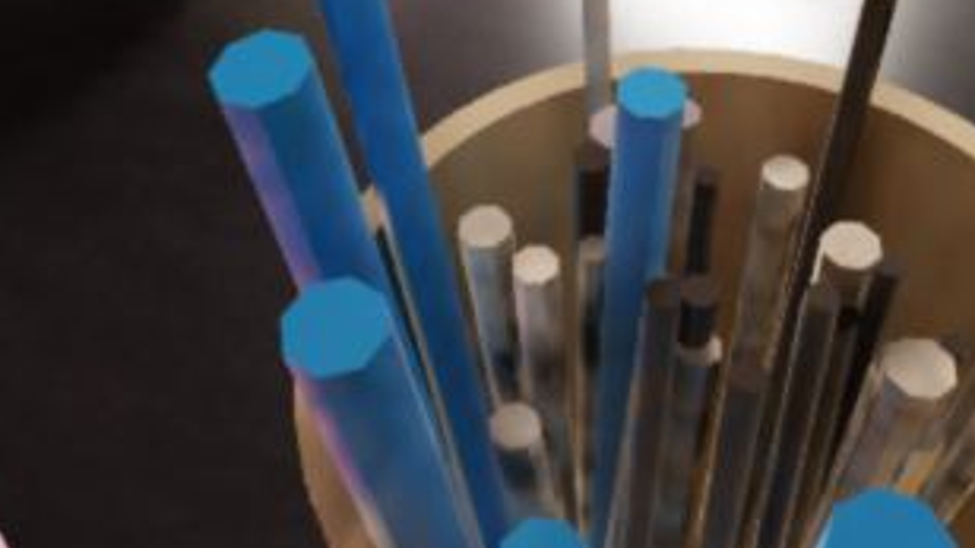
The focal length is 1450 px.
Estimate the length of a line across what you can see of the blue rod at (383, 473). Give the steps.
Actual size ≈ 1.0 cm
Endpoints: (346, 487), (439, 454)
Size in pixels = √((439 − 346)² + (487 − 454)²) = 99 px
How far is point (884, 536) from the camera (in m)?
0.11
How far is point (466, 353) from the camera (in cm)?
21.8
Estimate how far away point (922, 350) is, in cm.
15.9
